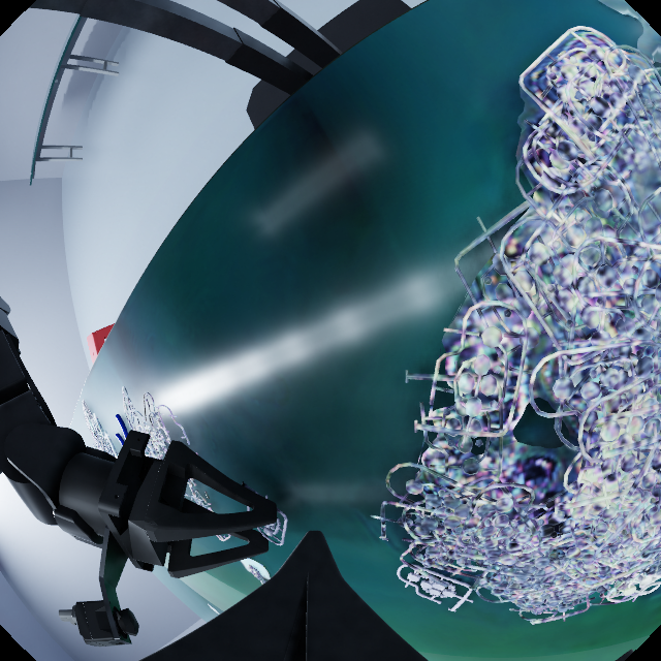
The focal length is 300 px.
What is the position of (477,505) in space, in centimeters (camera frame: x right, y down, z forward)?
(6.2, 7.4, 10.4)

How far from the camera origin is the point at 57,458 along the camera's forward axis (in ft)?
0.422

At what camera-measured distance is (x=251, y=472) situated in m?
0.206

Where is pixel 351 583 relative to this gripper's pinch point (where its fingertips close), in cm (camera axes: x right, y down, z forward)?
(2.1, 12.4, 9.4)

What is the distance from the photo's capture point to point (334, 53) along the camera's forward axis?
0.435m

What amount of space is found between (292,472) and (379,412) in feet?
0.272

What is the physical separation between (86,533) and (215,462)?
0.130 metres

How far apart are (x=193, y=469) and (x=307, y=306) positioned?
127 mm

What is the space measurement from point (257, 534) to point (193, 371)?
0.136 m

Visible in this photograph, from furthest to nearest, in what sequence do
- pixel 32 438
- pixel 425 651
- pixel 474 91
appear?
pixel 425 651 → pixel 32 438 → pixel 474 91

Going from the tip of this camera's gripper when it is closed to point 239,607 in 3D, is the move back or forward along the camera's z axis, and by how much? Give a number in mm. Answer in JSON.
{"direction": "back", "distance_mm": 48}

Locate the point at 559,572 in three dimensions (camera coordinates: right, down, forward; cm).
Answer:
(10.8, 11.5, 8.2)

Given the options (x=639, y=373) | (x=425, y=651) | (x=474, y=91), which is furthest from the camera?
(x=425, y=651)

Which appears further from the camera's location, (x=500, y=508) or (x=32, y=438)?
(x=32, y=438)

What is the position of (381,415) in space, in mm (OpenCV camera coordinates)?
(24, 39, 136)

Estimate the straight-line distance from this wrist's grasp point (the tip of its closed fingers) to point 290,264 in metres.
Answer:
0.121

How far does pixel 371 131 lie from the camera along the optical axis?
109 millimetres

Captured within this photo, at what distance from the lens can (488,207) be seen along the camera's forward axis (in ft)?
0.306

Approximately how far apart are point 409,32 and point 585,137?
8.8 cm

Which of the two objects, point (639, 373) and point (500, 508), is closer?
point (639, 373)

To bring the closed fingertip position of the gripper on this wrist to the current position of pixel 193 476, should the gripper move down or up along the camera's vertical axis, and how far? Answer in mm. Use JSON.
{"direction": "down", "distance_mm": 24}

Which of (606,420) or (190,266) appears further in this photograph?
(190,266)

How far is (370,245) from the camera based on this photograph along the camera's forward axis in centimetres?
12.2

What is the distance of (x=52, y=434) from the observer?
0.139m

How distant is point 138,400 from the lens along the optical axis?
1.034 ft

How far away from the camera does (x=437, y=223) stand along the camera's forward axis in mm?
105
